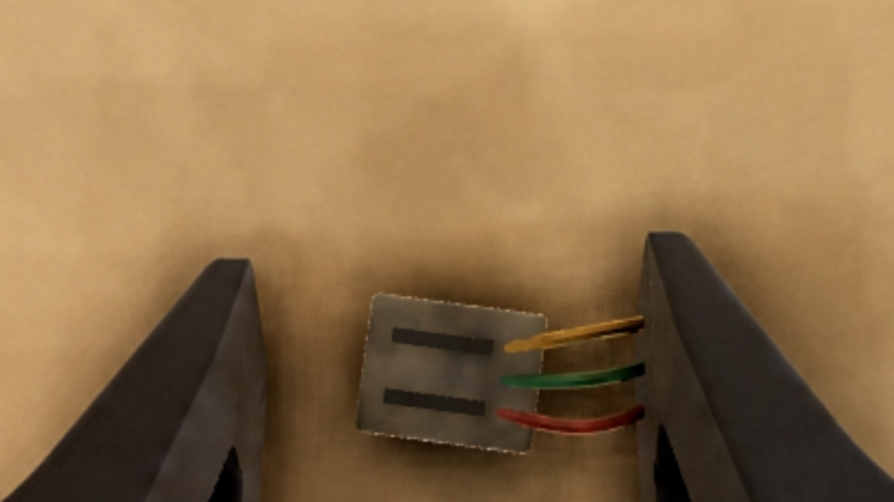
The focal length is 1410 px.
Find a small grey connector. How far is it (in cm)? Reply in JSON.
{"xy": [462, 394], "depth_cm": 11.1}
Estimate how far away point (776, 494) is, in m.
0.074
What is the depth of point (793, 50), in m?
0.122
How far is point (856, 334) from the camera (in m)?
0.121
